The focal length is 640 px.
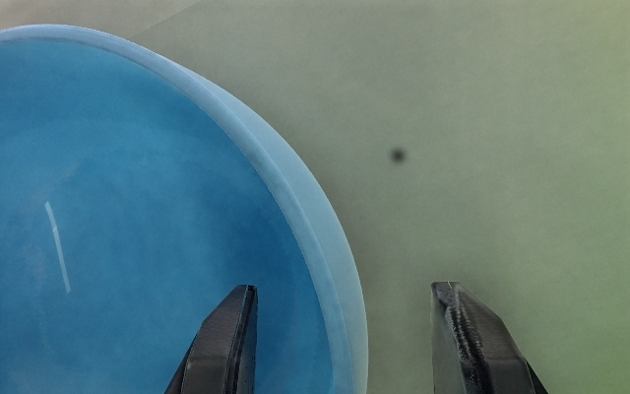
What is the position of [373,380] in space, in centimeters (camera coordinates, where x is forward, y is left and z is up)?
(16.8, -1.5, -4.8)

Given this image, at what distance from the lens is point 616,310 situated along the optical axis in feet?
0.46

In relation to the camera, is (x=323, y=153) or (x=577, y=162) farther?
(x=323, y=153)

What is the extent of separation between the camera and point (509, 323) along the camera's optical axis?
151 mm

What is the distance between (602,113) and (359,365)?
0.249 feet

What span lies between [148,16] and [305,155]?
62 millimetres

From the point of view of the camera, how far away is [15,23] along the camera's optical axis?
0.20m

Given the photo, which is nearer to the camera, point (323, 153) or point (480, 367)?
point (480, 367)

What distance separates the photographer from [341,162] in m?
0.16

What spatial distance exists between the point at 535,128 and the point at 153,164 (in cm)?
10.1

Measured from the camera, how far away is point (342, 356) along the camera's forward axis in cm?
10.5

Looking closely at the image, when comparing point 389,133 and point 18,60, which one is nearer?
point 18,60

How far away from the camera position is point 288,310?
0.17 meters

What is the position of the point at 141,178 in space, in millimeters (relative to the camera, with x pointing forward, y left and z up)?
(180, 49, 5)

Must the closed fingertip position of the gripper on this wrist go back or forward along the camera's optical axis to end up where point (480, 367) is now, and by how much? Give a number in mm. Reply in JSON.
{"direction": "back", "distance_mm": 34}

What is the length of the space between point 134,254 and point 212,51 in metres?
0.06

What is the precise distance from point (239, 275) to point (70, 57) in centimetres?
7.2

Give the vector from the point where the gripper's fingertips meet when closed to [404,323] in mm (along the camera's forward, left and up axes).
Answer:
(29, -18, -11)

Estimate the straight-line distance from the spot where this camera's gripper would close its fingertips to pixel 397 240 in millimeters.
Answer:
33

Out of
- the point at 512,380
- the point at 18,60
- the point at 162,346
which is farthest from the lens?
the point at 162,346

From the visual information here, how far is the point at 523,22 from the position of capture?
141 mm

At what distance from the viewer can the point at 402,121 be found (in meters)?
0.15

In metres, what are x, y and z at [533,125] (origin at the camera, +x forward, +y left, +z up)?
(0.143, -0.049, 0.016)

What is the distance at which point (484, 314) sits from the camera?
11.3 cm

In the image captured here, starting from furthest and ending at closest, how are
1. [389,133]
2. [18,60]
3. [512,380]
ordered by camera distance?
[389,133]
[18,60]
[512,380]

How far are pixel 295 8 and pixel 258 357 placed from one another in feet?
0.31

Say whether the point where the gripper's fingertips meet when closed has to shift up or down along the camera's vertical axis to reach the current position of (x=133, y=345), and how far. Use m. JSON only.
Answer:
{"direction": "down", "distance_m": 0.023}
